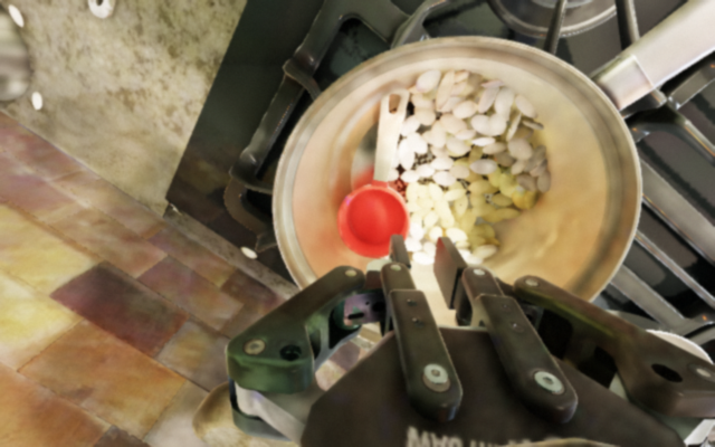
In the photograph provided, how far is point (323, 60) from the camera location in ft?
0.87

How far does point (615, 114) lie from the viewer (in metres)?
0.12

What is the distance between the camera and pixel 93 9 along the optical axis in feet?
0.91

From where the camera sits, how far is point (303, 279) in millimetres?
195

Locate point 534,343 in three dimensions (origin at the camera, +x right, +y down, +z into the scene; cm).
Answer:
(4.7, 3.2, 8.2)

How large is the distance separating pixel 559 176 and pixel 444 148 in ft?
0.24

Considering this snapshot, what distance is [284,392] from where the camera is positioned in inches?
3.07

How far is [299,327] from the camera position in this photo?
9.0cm

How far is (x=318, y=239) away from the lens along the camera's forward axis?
21.8cm

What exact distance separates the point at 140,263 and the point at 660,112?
46.1 cm

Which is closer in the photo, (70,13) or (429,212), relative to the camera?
(429,212)

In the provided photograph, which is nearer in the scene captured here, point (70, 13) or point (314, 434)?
point (314, 434)

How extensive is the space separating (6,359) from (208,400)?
13.8 cm

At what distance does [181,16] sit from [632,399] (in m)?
0.37

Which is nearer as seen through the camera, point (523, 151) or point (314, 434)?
point (314, 434)

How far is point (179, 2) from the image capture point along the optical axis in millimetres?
267

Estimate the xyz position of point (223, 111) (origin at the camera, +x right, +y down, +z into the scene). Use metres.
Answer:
(-0.129, -0.108, 0.299)
